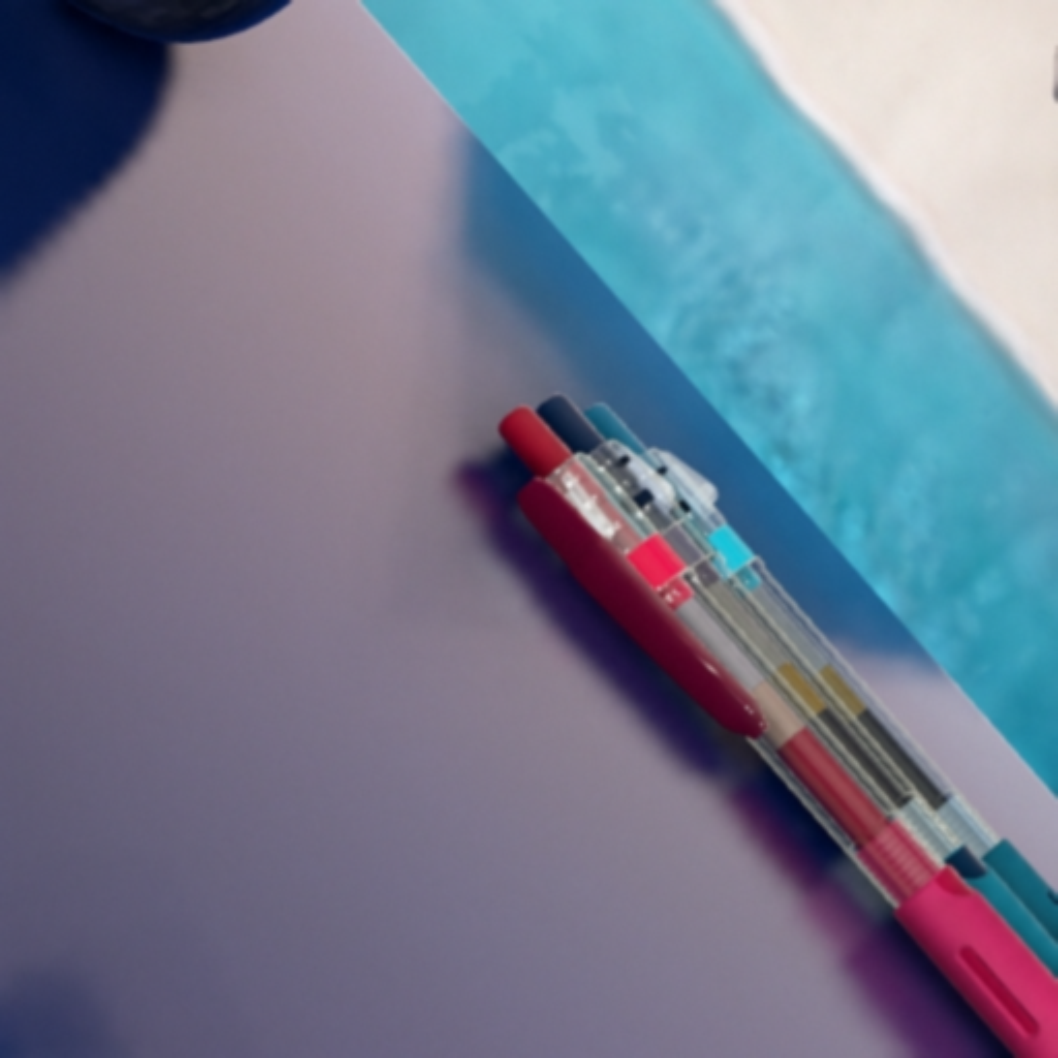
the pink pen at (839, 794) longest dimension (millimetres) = 87
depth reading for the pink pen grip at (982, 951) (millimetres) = 574
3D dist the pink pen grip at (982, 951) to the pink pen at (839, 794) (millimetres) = 29
